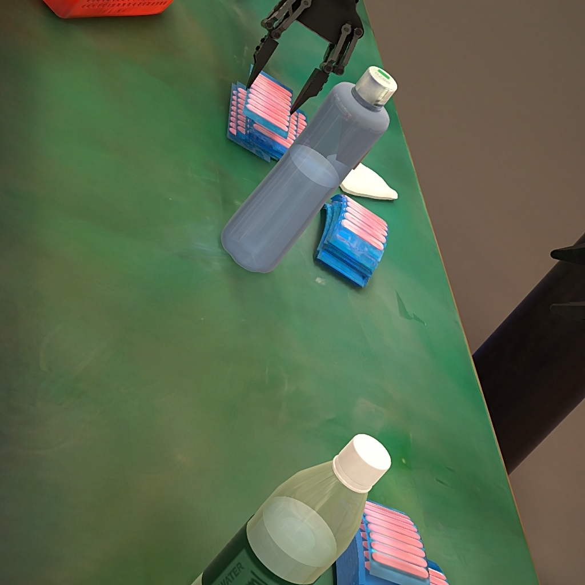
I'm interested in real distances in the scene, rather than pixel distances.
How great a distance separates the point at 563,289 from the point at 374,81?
0.48 m

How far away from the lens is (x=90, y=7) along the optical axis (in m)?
1.85

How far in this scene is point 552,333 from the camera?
197.9 cm

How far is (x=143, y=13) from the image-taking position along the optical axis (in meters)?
1.94

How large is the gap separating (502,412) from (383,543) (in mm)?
643

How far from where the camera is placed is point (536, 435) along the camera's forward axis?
80.82 inches

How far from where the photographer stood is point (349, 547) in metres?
1.42

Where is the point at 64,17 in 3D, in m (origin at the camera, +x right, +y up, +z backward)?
(-0.236, 0.285, -1.831)

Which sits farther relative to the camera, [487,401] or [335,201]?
[487,401]

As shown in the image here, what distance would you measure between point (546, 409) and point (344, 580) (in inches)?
26.54

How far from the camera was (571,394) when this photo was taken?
6.605 ft

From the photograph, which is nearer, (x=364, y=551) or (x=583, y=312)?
(x=364, y=551)

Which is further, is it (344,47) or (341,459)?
(344,47)

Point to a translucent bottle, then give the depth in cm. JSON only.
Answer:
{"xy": [299, 192], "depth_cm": 163.6}

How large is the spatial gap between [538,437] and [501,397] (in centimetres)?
7.5

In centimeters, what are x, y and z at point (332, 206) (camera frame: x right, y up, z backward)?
(4.2, 9.0, -184.8)

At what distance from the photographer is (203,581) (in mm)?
1219

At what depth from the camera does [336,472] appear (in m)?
1.16
